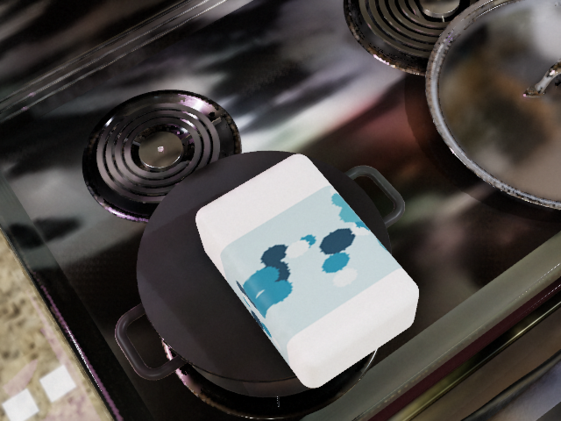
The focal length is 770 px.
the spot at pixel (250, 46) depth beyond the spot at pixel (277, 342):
0.339 meters
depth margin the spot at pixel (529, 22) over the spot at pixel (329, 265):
0.303 meters
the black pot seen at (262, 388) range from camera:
0.660 meters
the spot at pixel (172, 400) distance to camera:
0.726 meters
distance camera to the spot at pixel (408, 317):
0.609 meters
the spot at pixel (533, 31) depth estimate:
0.886 meters
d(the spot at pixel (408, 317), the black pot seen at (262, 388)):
0.145 meters
